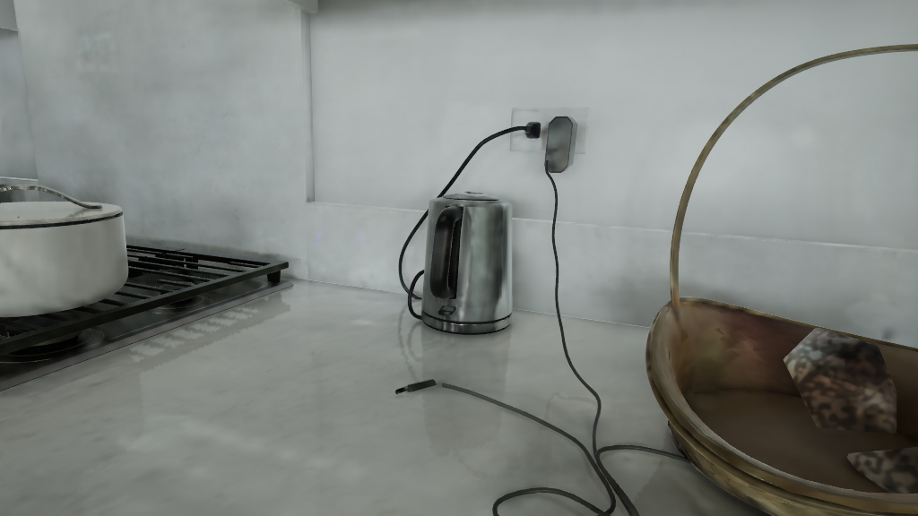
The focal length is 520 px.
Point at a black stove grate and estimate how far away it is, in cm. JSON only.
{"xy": [275, 270], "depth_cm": 91.5}
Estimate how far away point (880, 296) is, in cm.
68.1
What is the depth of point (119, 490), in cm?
39.2
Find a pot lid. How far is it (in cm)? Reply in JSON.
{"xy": [40, 214], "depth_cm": 62.8}
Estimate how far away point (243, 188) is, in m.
1.021
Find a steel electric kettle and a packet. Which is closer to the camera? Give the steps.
Steel electric kettle: at (484, 221), depth ≈ 71.3 cm
Packet: at (854, 367), depth ≈ 47.1 cm
Depths: 47.1 < 71.3
Answer: packet
